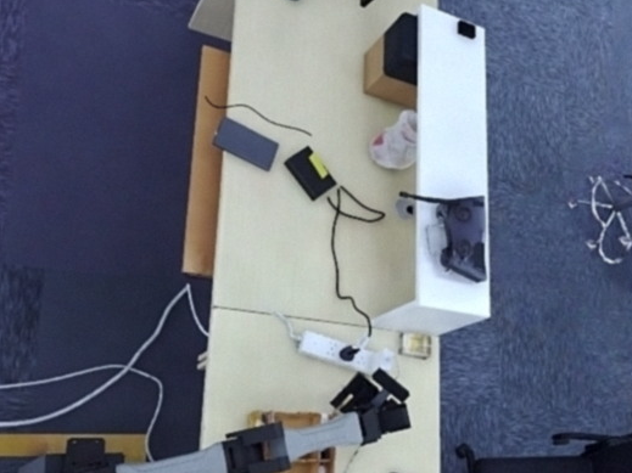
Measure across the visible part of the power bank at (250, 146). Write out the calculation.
Real size ~ 14.6 cm
Edge pixels: (218, 130), (273, 158)
Apparent size = sqrt((273 - 218)**2 + (158 - 130)**2) = 62 px
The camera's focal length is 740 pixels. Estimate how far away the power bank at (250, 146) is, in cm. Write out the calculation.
Distance = focal length * real size / apparent size = 740 * 14.6 / 62 = 174.3 cm
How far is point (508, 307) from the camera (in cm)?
309.6
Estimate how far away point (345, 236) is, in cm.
191.1
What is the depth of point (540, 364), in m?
3.115
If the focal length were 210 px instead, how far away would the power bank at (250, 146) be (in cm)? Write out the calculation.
Distance = focal length * real size / apparent size = 210 * 14.6 / 62 = 49.5 cm
